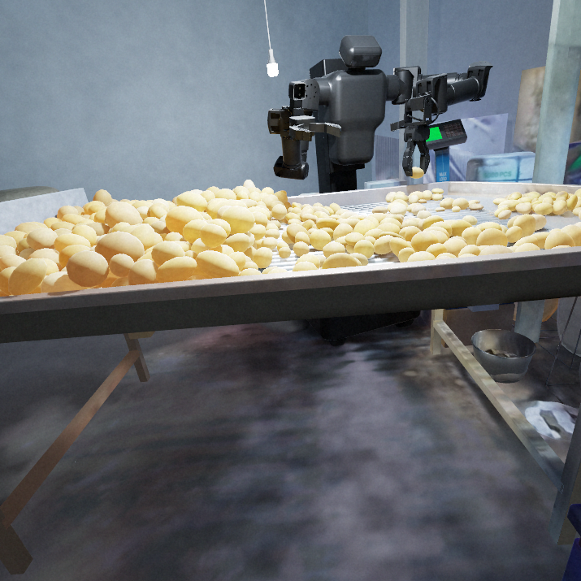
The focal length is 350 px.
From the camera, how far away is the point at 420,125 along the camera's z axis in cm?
128.5

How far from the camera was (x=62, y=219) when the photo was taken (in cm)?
114.4

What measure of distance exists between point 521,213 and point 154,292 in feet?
3.331

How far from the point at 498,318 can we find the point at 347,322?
28.25 inches

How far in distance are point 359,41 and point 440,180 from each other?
829 mm

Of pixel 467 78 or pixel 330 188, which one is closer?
pixel 467 78

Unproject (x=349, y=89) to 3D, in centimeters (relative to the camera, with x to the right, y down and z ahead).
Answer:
(24.3, -82.0, 142.7)

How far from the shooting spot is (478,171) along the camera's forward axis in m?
2.184

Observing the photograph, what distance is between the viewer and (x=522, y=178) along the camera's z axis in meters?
2.092

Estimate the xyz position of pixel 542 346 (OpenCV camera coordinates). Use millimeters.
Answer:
(1188, 264, 1617)

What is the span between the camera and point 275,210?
3.586ft

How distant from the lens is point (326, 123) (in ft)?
3.722

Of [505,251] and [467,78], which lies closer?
[505,251]

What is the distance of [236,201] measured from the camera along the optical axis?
95.9cm

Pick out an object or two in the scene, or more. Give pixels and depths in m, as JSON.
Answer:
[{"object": "blue scale post", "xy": [440, 166], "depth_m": 1.829}]

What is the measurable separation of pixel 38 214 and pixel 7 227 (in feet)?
0.482

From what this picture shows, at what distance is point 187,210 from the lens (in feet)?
2.660

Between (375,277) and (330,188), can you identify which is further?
(330,188)
